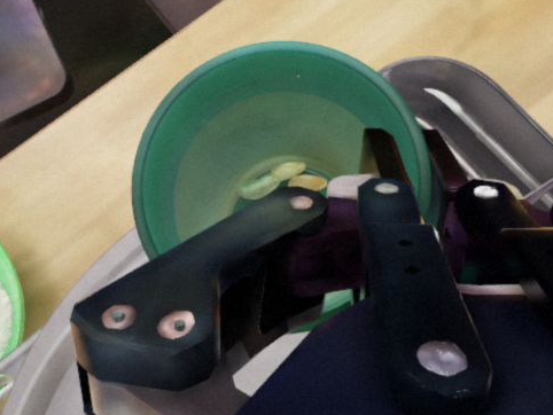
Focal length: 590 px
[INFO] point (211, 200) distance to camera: 20.8 cm
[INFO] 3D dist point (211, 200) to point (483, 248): 11.3 cm
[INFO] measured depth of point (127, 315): 8.8 cm
